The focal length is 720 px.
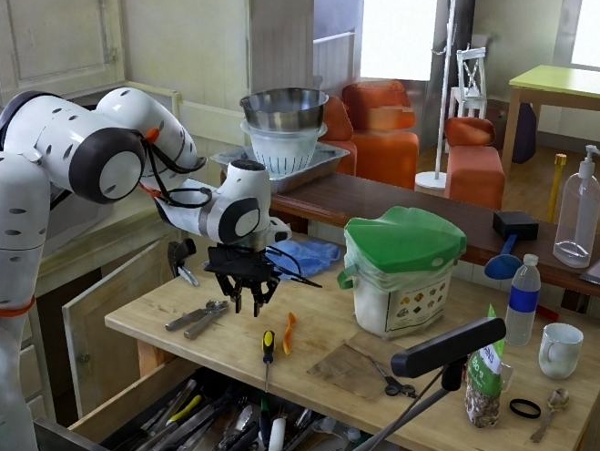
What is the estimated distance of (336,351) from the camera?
5.102 ft

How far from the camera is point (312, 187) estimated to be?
6.665 feet

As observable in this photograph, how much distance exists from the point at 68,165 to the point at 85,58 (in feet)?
4.33

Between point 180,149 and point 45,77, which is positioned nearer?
point 180,149

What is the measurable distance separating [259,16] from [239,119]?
295mm

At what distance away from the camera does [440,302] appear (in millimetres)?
1650

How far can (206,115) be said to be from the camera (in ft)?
7.30

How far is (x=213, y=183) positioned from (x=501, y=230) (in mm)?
981

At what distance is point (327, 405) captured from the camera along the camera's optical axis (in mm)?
1384

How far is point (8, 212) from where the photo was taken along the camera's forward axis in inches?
36.91

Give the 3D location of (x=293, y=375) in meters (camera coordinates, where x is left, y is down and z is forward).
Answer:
(0.013, 0.310, 1.474)

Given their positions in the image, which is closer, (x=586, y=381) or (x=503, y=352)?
(x=586, y=381)

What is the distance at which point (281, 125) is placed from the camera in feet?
6.35

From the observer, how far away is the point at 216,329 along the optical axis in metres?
1.64

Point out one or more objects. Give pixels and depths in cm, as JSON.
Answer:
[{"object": "green lidded white container", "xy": [385, 257], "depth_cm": 150.0}]

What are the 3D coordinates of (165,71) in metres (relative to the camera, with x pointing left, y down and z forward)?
(0.408, -0.468, 2.278)

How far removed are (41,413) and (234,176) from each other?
1.13m

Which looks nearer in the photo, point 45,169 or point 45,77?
point 45,169
